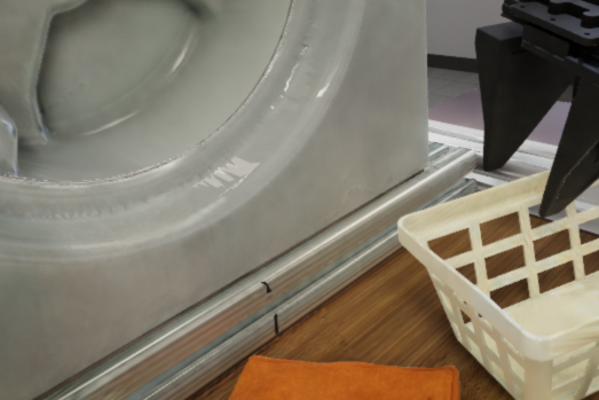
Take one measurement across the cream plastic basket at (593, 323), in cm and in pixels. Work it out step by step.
Actual span ≈ 10.7 cm
Edge pixels: (529, 175), (598, 390)
Span in pixels = √((598 - 529)² + (390 - 175)²) = 226 px
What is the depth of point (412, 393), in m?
0.24
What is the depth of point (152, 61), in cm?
35.8
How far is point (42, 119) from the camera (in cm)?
31.8
